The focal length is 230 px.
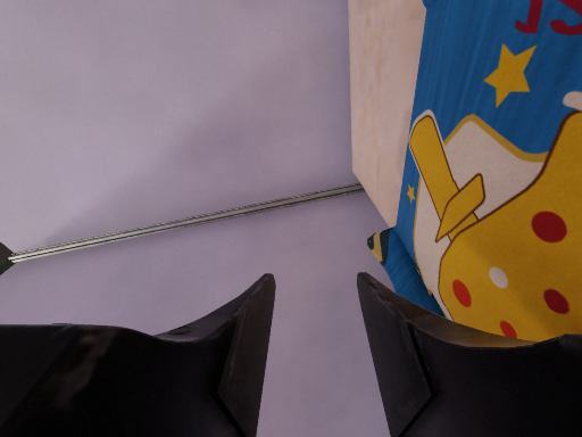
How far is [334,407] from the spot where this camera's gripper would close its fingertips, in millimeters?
231

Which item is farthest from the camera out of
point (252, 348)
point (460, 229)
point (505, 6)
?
point (460, 229)

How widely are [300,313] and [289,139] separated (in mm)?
366

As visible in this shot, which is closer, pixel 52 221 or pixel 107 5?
pixel 107 5

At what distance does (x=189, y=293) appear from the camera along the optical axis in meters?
0.44

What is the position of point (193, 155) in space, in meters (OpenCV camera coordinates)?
(-0.223, -0.145, 0.534)

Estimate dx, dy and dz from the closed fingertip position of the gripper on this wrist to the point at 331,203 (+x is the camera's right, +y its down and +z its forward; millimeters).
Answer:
(89, -70, 462)

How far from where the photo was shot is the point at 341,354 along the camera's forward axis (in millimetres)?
309

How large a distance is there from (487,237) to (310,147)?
0.43m

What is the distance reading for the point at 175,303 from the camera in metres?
0.43

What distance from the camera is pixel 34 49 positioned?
405 mm

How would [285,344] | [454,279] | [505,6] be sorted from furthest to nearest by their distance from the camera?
[285,344], [454,279], [505,6]

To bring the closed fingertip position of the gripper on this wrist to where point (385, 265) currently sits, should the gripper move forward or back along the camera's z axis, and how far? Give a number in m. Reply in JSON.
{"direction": "forward", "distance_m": 0.161}

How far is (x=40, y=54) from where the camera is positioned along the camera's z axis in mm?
410

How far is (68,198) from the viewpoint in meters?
0.58

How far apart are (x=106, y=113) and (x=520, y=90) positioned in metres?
0.62

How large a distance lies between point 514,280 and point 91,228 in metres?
0.83

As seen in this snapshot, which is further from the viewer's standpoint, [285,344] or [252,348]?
[285,344]

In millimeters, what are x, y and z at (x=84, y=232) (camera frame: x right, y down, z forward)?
(-565, 39, 638)

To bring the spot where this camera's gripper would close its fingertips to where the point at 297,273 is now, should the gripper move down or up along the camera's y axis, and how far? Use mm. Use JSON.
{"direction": "down", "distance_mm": 71}

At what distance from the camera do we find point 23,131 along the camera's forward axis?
481 mm

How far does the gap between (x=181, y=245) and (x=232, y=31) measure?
458 millimetres

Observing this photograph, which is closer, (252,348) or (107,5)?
(252,348)

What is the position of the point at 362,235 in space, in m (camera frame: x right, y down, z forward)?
(0.146, 0.034, 0.478)

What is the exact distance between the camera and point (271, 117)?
1.632 feet

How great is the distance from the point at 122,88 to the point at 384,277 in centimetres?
59.6

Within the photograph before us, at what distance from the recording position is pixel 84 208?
0.60m
